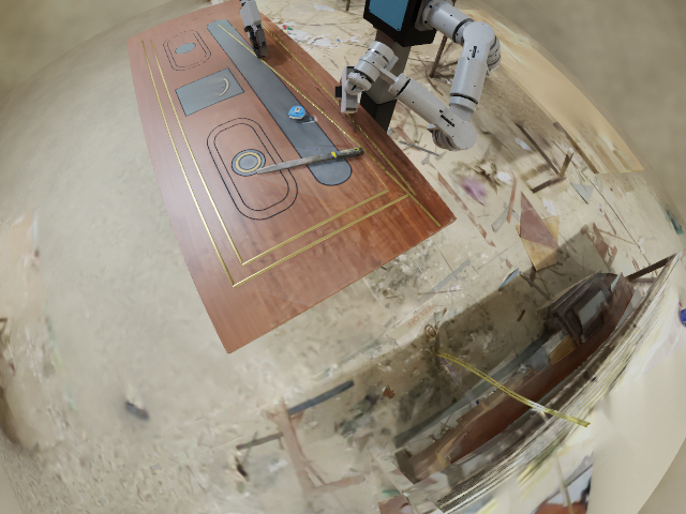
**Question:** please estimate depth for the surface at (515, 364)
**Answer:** 1750mm

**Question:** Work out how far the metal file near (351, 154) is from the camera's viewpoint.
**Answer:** 1058mm

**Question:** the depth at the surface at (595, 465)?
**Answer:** 845mm

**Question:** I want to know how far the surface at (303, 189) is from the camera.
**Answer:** 1007mm

